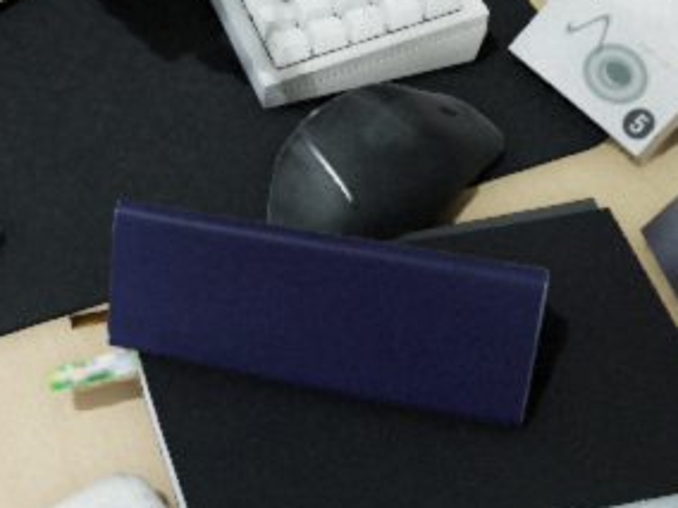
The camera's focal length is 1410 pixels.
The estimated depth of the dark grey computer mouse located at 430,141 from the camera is 0.635 m.
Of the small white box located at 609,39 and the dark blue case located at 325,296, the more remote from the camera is the small white box.
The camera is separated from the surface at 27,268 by 0.617 m.
